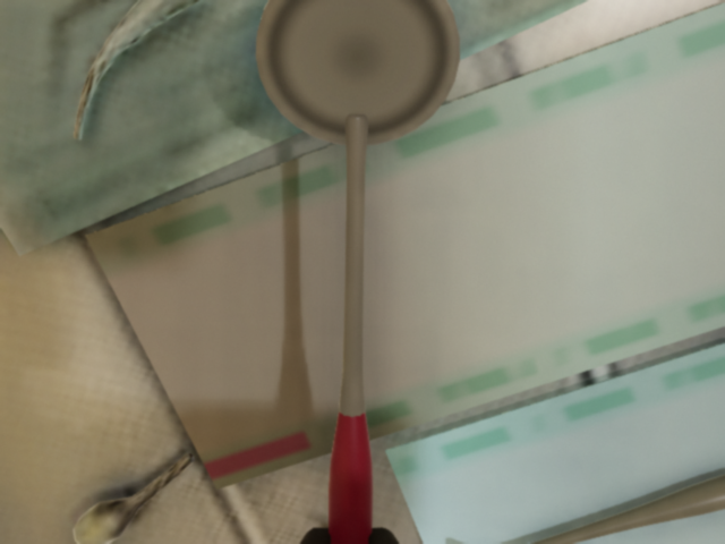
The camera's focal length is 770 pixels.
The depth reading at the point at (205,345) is 12.4cm.
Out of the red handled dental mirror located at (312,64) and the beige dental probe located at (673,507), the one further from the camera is the beige dental probe.
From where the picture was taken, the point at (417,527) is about 13.8cm away.
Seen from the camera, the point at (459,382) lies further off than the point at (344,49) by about 4.8cm.
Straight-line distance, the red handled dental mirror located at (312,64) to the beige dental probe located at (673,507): 10.0cm.
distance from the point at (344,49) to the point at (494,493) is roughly 8.7cm
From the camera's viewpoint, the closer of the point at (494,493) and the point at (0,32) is the point at (0,32).
